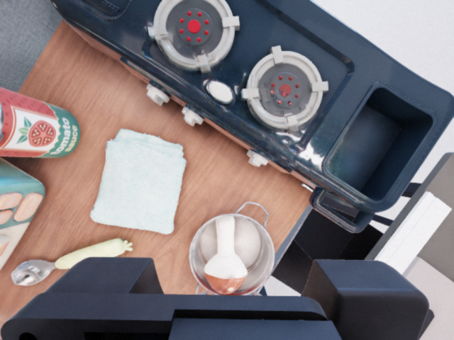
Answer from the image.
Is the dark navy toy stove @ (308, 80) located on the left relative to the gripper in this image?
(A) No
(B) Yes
(A)
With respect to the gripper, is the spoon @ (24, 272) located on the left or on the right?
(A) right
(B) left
(B)
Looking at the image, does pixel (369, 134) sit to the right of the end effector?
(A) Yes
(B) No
(A)
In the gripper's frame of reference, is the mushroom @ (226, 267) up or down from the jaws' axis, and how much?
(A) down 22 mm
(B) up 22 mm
(A)
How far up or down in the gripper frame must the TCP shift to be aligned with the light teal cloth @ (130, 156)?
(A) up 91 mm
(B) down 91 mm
(A)
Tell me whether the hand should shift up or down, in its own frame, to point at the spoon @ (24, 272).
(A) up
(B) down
(B)
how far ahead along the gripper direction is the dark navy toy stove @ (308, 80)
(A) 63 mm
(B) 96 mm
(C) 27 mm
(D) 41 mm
(B)
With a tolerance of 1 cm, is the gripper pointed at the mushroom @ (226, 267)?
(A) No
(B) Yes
(A)
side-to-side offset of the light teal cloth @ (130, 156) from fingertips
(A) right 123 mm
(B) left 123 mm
(B)
